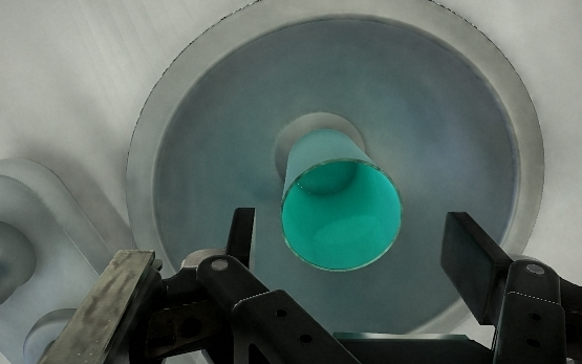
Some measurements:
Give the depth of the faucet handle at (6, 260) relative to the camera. Approx. 15.7 centimeters
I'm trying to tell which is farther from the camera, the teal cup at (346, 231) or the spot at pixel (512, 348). The teal cup at (346, 231)
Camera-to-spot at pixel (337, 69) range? Approx. 21.5 centimeters
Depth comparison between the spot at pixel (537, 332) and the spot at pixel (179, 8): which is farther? The spot at pixel (179, 8)
